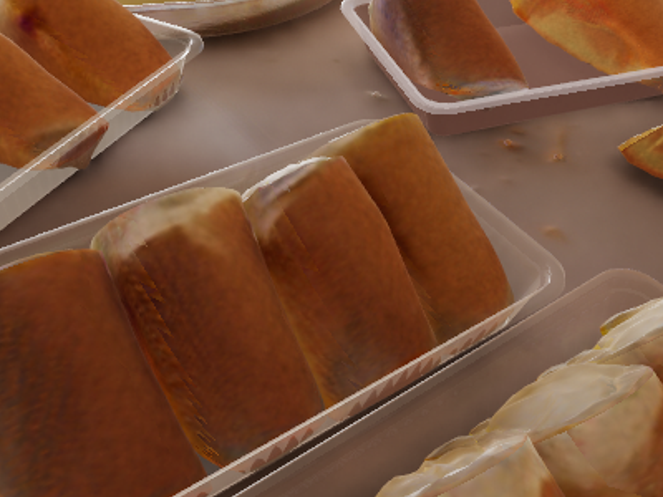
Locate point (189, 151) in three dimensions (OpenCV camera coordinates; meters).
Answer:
(-0.070, -0.049, 0.383)

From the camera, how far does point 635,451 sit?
182 millimetres

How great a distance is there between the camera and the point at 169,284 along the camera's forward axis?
9.48 inches

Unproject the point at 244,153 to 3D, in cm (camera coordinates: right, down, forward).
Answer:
(-4.3, -4.8, 38.2)

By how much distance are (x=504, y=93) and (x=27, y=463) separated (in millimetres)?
274

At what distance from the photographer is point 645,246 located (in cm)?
33.5

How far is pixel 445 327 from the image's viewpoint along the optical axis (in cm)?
27.9

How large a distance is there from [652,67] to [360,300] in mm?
262

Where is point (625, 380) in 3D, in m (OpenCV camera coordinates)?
(0.082, 0.036, 0.202)

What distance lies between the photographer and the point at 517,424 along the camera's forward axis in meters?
0.216

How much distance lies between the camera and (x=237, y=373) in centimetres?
24.0

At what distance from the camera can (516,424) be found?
0.217m

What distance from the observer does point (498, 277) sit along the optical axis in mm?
288

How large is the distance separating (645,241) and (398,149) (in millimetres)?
136

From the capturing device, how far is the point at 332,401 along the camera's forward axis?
0.260 metres
